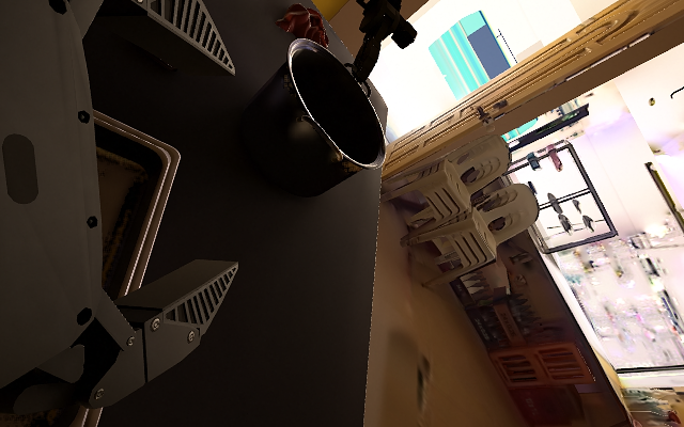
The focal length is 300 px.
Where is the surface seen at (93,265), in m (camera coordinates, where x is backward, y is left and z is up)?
(-0.072, 0.060, -0.013)

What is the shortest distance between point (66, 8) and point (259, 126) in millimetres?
495

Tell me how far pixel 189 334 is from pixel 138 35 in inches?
5.11

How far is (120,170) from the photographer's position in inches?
14.80

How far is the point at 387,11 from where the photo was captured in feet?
2.190

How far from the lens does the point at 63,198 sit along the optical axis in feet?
0.212

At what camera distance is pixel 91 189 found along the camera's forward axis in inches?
2.79

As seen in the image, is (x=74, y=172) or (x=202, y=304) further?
(x=202, y=304)

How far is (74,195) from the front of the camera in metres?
0.067

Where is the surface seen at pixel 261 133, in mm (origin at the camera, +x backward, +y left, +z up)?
(-537, 145, 143)

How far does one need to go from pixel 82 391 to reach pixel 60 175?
0.227ft

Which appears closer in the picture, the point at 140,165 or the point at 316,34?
the point at 140,165

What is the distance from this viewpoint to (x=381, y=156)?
0.629m

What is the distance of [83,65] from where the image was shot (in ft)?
0.223

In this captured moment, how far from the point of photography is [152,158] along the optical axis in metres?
0.377

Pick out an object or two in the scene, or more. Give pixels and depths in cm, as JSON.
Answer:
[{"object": "red crumpled cloth", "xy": [295, 14], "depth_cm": 89.1}, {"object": "large cooking pot", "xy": [300, 109], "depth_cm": 48.1}]

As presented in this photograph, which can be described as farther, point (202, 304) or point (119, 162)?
point (119, 162)

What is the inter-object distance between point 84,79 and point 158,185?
327 millimetres
